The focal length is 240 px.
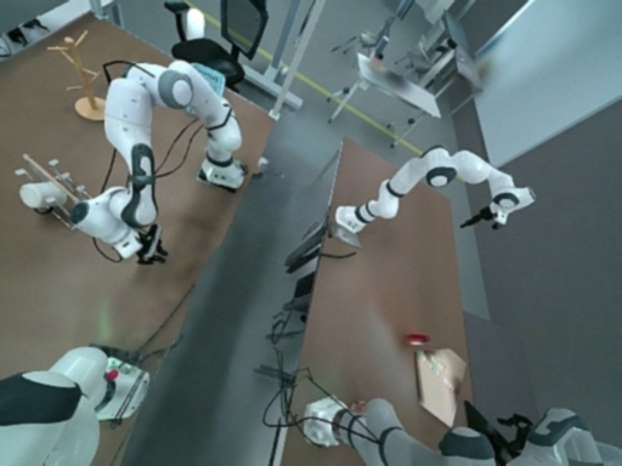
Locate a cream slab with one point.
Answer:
(437, 379)

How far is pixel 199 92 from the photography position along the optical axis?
84.2 cm

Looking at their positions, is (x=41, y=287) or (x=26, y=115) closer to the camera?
(x=41, y=287)

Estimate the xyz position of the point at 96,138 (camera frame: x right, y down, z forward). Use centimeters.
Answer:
(-102.0, -44.8, 115.1)

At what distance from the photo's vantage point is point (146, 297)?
99.9 cm

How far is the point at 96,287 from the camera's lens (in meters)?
0.942

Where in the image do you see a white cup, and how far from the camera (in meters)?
(34, 200), 0.857 meters

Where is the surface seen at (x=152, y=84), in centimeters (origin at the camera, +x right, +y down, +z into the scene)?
(-46.1, -43.3, 70.4)

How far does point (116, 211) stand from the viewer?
74.1cm

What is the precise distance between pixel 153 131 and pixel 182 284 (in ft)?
2.775

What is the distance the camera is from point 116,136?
685 mm

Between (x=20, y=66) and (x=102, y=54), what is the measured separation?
362mm

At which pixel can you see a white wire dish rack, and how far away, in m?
(28, 158), 0.860 m

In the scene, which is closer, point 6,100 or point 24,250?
point 24,250

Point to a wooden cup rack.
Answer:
(84,104)

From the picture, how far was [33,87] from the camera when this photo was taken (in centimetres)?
111.4

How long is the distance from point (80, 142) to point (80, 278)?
644 mm

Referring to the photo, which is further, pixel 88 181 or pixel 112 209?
pixel 88 181

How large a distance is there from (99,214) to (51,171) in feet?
1.932

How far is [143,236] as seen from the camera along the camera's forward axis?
0.864m

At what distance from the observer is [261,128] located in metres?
1.648
